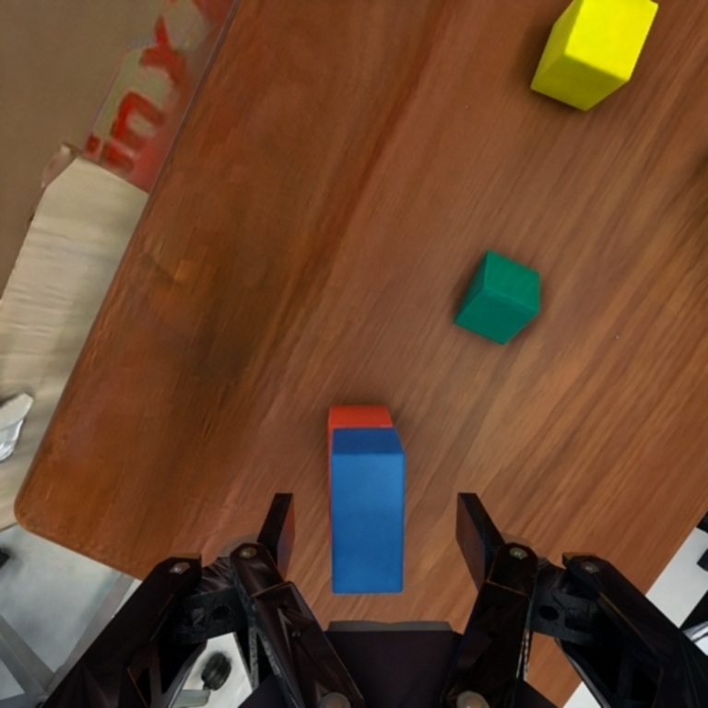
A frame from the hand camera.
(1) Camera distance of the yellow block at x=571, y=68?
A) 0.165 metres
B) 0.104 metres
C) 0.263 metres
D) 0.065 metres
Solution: A
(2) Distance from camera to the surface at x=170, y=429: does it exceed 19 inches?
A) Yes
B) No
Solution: B
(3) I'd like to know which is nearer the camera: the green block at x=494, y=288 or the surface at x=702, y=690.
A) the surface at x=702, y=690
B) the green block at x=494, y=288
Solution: A
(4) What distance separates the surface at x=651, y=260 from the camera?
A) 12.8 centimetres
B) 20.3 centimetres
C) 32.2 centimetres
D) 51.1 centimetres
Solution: B
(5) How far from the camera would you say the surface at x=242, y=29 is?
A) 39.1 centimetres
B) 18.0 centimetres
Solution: B
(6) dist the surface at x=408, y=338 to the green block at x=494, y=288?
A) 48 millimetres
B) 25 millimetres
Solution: A
